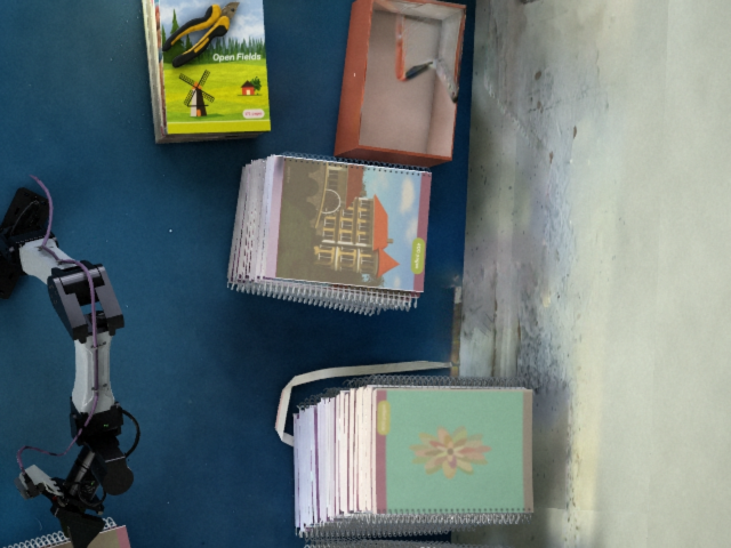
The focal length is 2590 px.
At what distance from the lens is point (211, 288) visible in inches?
190.10

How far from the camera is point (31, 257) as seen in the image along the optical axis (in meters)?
4.49

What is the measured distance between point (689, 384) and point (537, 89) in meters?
0.84

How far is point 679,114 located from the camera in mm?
4286

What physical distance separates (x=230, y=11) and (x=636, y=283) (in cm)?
93.8

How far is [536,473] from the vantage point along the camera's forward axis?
15.403ft

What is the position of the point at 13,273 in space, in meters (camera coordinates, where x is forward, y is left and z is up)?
(4.674, 0.636, 0.001)

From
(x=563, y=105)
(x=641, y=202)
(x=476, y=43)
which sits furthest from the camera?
(x=476, y=43)

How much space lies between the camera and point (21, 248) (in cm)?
452.2

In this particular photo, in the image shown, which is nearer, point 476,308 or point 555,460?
point 555,460

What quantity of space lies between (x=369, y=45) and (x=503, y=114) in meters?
0.29

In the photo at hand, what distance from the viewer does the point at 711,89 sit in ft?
13.74

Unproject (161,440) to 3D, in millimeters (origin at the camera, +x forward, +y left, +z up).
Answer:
(4776, 376, -306)

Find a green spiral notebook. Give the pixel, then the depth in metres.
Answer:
(416, 443), 4.462 metres

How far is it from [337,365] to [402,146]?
0.44 m

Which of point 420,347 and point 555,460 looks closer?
point 555,460

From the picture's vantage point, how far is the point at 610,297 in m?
4.47

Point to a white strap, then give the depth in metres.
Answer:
[345,372], 4.869 metres

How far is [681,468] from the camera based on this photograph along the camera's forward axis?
418.7cm
